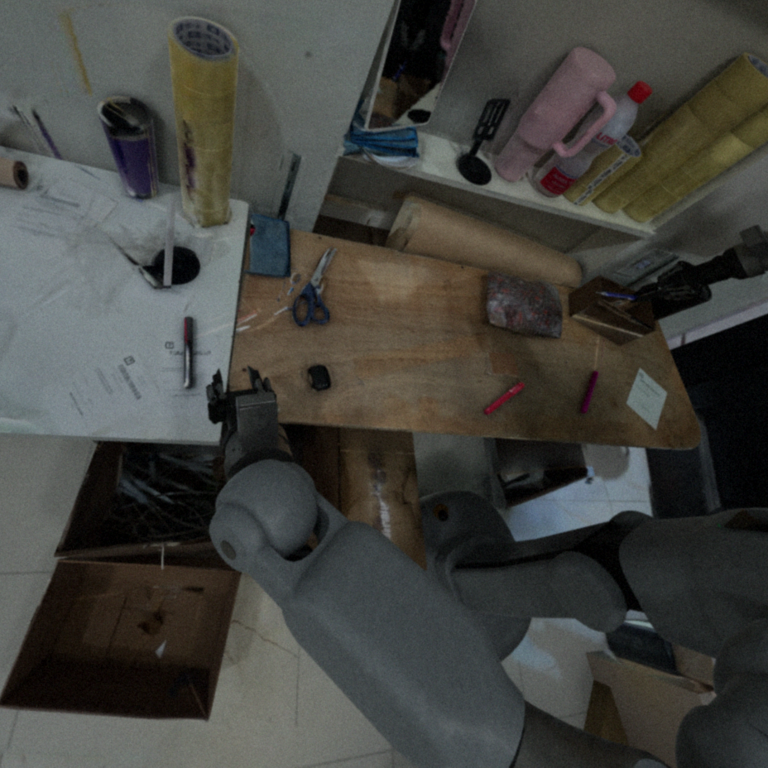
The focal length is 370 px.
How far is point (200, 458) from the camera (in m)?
1.22
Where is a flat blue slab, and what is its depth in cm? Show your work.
Position in the image: (268, 235)
Endpoints: (249, 244), (290, 245)
Size in the image = sqrt((290 - 249)^2 + (245 - 244)^2) = 41 px
Physical size ≈ 9.0 cm
Distance from the camera = focal length * physical size / size in the image = 370 * 9.0 / 41 = 81.2 cm
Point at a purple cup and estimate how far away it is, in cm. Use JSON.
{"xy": [136, 171], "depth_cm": 71.0}
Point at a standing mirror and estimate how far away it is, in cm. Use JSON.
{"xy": [421, 63], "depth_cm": 64.6}
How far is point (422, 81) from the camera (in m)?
0.68
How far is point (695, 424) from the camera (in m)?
1.03
